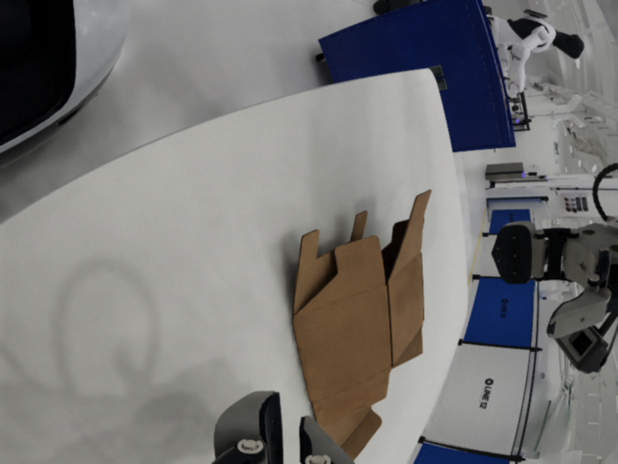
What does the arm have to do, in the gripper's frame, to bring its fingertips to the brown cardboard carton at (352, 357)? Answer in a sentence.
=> 4.2 cm to the right, 0.2 cm up and 7.9 cm forward to get there.
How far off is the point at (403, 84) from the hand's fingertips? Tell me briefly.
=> Estimated at 38.7 cm.
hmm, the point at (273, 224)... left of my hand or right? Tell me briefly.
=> The point at (273, 224)? left.
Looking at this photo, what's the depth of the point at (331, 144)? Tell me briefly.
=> The camera is 22.7 cm from the point at (331, 144).
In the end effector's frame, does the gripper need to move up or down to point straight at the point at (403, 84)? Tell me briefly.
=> Shift up.
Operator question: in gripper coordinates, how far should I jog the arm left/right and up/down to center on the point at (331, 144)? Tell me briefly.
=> Go 2.6 cm to the right and 16.3 cm up.
